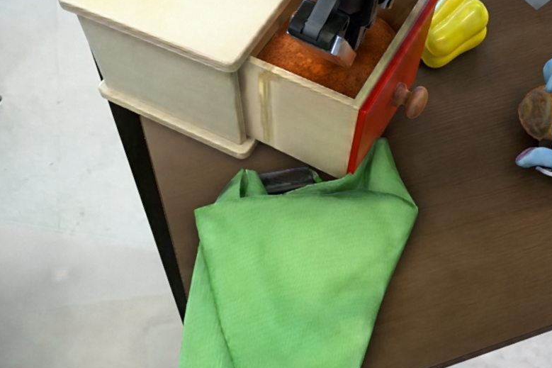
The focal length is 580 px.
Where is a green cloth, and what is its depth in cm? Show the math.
Location: (304, 312)
Opposite edges: (192, 279), (367, 344)
Apparent size = √((367 − 192)² + (344 − 279)²) = 187 px
Physical size ≈ 11.8 cm
Depth = focal length × physical size / apparent size = 580 × 11.8 / 187 = 36.6 cm
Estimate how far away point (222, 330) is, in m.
0.359
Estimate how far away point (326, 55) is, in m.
0.343
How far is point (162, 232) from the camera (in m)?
0.669
